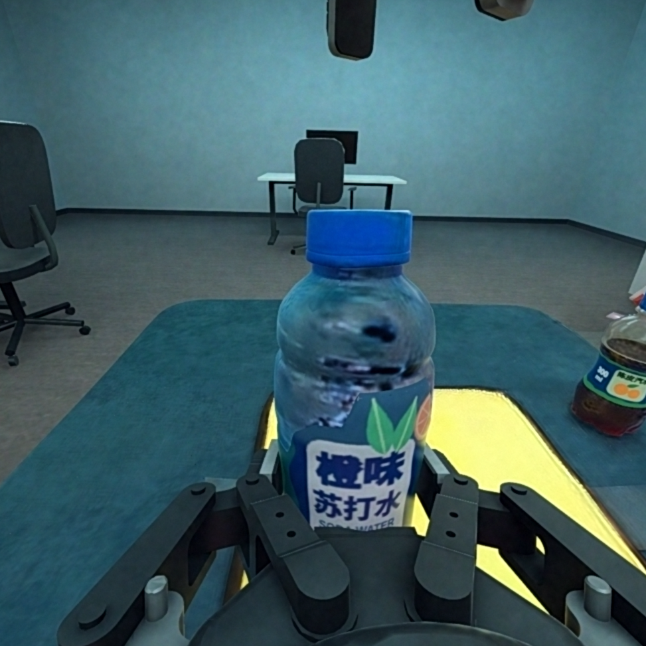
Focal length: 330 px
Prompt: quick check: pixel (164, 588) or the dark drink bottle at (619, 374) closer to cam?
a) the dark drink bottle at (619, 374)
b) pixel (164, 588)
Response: b

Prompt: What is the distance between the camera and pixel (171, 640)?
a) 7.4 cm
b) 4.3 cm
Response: a

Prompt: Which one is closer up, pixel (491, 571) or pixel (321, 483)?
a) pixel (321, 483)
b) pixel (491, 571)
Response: a

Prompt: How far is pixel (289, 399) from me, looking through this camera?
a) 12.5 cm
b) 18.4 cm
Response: a

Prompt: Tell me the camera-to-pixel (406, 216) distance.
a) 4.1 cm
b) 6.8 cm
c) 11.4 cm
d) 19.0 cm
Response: c

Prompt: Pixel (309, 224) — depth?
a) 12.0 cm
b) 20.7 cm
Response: a

